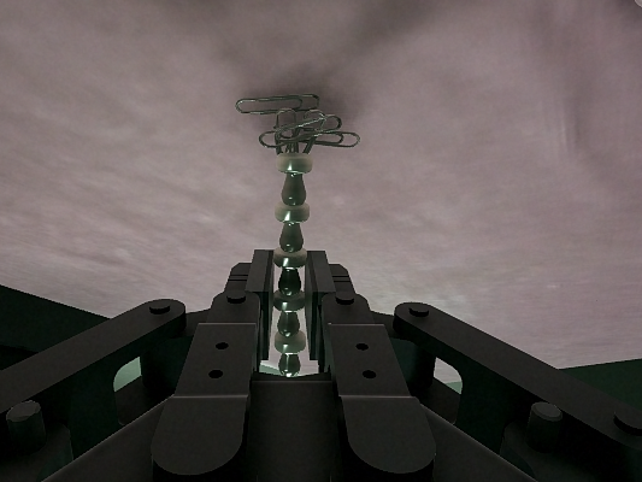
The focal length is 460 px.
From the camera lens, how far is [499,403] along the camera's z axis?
0.093 metres

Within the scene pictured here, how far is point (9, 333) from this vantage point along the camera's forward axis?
39.1 cm

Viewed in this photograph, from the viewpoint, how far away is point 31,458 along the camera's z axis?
0.075 metres

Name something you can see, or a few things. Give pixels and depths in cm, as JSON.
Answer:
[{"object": "small metal paper clip", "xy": [314, 134], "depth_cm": 14.2}, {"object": "dark segmented rod", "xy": [288, 317], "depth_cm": 16.1}]

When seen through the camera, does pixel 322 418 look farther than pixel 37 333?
No

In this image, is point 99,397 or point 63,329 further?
point 63,329

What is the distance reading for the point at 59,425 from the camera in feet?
0.270

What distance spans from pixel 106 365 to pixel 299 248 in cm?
7.4

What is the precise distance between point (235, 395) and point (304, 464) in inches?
0.59

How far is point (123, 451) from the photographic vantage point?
69 mm

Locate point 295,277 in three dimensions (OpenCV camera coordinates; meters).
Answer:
(-0.009, 0.013, 0.156)

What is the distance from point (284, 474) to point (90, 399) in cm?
4.7

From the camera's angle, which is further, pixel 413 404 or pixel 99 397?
pixel 99 397

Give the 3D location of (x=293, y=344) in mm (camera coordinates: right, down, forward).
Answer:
(-10, 36, 160)

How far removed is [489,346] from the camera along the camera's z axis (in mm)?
102

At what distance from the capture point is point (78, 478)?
0.064 meters

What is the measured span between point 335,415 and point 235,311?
1.64 inches

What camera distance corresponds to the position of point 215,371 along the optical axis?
8.0cm
